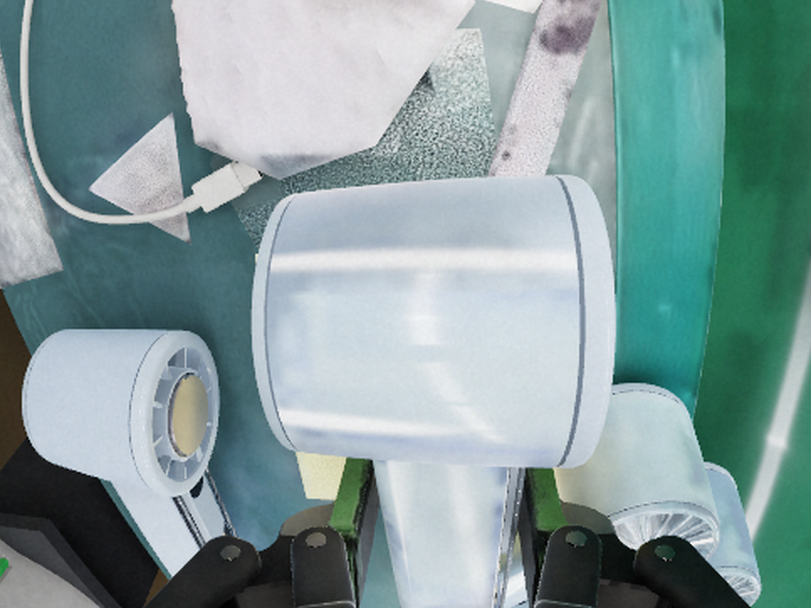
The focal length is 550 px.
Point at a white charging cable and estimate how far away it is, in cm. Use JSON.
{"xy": [165, 212], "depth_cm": 16.9}
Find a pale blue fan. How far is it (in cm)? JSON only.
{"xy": [432, 316], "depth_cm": 8.3}
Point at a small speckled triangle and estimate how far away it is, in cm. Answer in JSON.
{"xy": [146, 177], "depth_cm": 16.5}
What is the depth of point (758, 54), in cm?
15.8
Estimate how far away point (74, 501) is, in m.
0.37
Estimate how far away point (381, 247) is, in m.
0.09
